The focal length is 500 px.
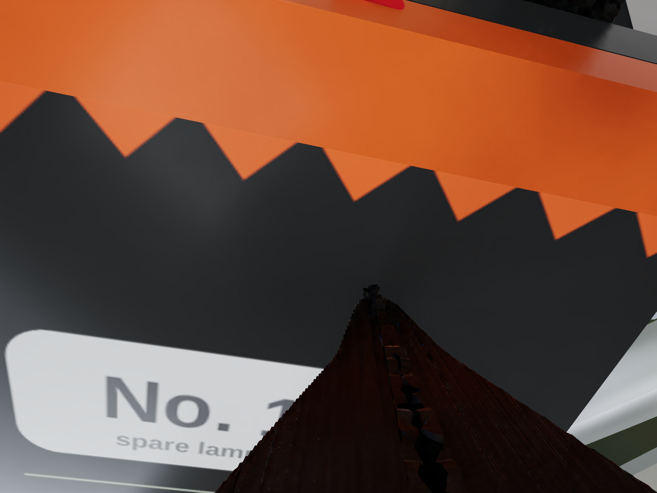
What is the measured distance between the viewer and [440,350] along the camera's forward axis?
0.246 feet

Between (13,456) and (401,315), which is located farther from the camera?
(13,456)

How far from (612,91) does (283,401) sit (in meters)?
0.104

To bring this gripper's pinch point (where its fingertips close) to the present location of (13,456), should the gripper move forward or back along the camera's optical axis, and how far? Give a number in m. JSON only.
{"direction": "forward", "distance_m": 0.030}

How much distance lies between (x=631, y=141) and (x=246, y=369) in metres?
0.099

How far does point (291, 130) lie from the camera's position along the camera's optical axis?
0.093m

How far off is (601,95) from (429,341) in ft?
0.182

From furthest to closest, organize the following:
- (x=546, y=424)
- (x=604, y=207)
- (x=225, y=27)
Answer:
1. (x=604, y=207)
2. (x=225, y=27)
3. (x=546, y=424)

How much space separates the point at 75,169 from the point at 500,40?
0.083 meters

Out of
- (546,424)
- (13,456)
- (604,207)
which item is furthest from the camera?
(13,456)

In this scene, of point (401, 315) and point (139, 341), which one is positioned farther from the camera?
point (139, 341)

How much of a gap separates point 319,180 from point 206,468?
0.326 feet

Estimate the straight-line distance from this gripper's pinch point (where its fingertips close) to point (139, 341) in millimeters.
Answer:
56

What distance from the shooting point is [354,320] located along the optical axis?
0.292 ft

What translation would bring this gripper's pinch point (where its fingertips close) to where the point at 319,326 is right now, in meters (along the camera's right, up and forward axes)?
(-0.012, -0.003, 0.007)

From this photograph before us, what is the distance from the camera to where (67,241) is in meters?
0.104

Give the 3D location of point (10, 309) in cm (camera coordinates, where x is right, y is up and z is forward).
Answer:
(-7.3, -1.4, 11.3)

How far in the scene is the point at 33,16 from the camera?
81mm

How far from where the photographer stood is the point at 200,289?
0.367 ft

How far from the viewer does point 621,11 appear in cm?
17.4

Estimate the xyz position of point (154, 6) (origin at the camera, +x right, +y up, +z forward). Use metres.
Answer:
(-0.028, 0.039, 0.081)

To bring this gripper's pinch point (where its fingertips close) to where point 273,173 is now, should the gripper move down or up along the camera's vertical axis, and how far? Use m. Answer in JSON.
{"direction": "up", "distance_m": 0.030}

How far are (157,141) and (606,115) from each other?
84 millimetres

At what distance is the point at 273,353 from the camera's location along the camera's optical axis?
0.404ft

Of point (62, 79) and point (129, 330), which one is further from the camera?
point (129, 330)

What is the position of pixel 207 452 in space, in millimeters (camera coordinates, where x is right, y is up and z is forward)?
(-35, -59, 143)

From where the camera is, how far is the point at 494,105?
0.299 ft
